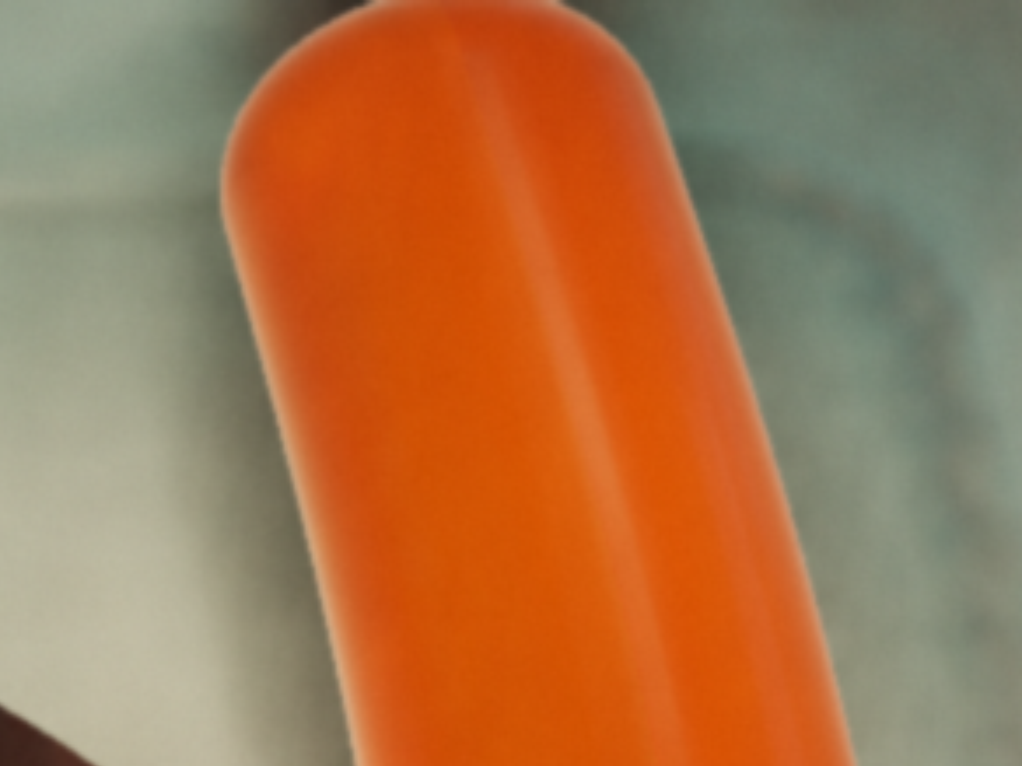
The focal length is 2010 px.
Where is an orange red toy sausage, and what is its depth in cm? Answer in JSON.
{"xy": [600, 529], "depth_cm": 10.1}
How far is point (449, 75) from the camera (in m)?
0.11
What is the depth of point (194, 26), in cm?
11.9
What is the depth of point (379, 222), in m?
0.11
